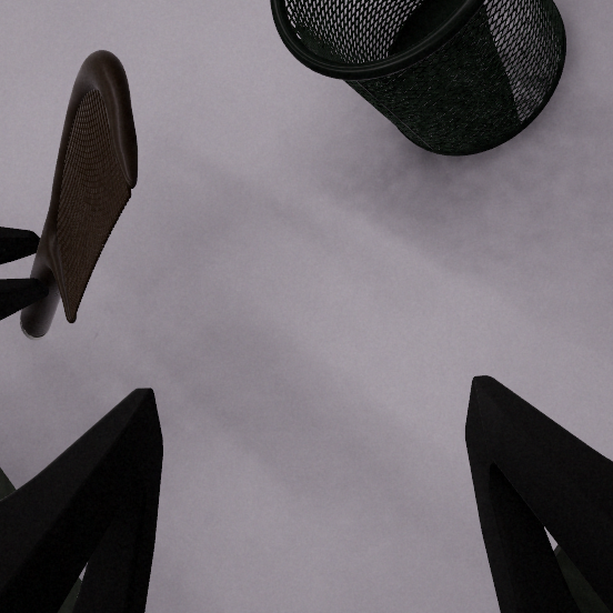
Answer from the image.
the black mesh cup @ [451, 28] distance from viewpoint	8.2 inches.
range the brown comb @ [91, 114] to the black mesh cup @ [451, 28]	4.4 inches.
camera-to-brown comb @ [91, 114] distance	7.2 inches.
3D distance between the point at [610, 576] and the point at [121, 545]	2.7 inches.
